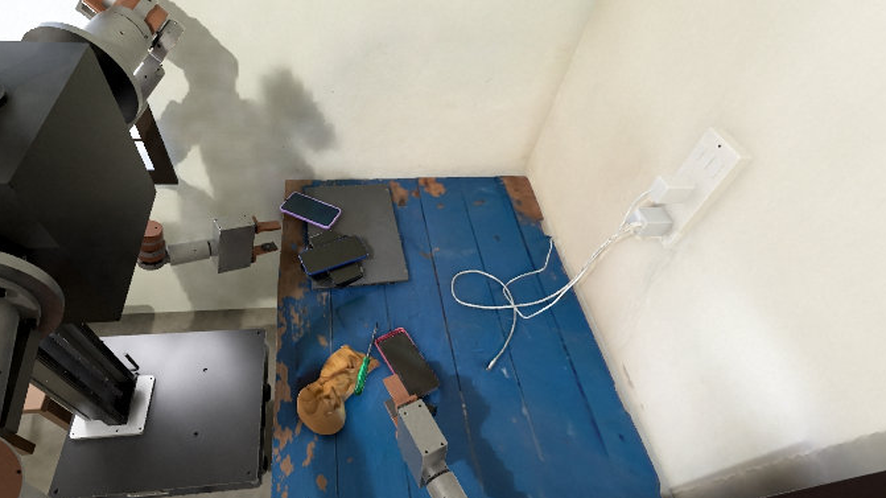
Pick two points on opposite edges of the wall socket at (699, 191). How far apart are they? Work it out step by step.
True span ≈ 9.0 cm
Edges: (676, 171), (713, 203)
Span in pixels = √((713 − 676)² + (203 − 171)²) = 49 px
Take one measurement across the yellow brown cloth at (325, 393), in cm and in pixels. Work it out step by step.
True span ≈ 19.7 cm
Edges: (313, 431), (342, 346)
Span in pixels = √((342 − 313)² + (431 − 346)²) = 90 px
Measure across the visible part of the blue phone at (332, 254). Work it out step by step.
True span ≈ 16.6 cm
Edges: (302, 264), (364, 244)
Span in pixels = √((364 − 302)² + (264 − 244)²) = 65 px
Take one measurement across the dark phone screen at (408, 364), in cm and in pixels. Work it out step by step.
True span ≈ 16.0 cm
Edges: (390, 336), (427, 393)
Span in pixels = √((427 − 390)² + (393 − 336)²) = 68 px
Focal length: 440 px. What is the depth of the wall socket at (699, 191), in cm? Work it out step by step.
Depth = focal length × true span / span in pixels = 440 × 9.0 / 49 = 80.8 cm
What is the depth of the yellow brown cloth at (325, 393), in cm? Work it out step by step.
Depth = focal length × true span / span in pixels = 440 × 19.7 / 90 = 96.3 cm
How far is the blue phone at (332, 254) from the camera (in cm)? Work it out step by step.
Depth = focal length × true span / span in pixels = 440 × 16.6 / 65 = 112.4 cm
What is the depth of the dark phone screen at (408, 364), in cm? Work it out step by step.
Depth = focal length × true span / span in pixels = 440 × 16.0 / 68 = 103.5 cm
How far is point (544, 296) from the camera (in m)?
1.161
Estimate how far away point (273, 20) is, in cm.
100.5
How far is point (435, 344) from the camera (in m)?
1.050
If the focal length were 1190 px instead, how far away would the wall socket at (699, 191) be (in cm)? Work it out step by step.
Depth = focal length × true span / span in pixels = 1190 × 9.0 / 49 = 218.6 cm
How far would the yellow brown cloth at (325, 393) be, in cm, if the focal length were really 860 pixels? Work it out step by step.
Depth = focal length × true span / span in pixels = 860 × 19.7 / 90 = 188.2 cm
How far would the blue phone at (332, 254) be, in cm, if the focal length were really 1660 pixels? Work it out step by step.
Depth = focal length × true span / span in pixels = 1660 × 16.6 / 65 = 423.9 cm
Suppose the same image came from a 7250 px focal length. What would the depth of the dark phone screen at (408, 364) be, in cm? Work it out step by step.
Depth = focal length × true span / span in pixels = 7250 × 16.0 / 68 = 1705.9 cm
